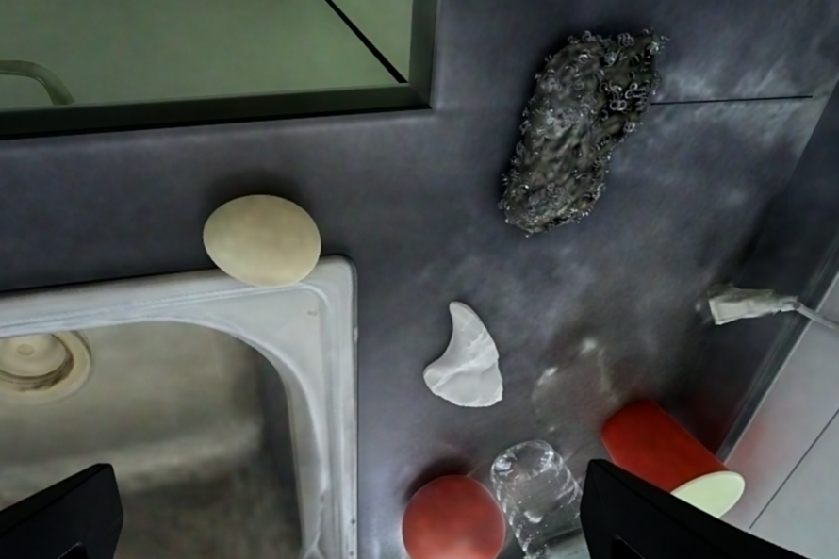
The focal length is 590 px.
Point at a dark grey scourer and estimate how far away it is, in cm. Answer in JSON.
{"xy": [613, 86], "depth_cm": 27.5}
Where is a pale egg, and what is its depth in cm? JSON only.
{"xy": [274, 229], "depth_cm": 26.5}
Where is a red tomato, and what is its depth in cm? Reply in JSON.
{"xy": [447, 545], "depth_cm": 43.0}
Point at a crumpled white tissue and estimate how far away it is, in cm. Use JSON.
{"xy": [475, 380], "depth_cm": 39.1}
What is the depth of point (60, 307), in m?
0.297
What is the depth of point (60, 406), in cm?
54.5
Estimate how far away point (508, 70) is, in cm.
28.5
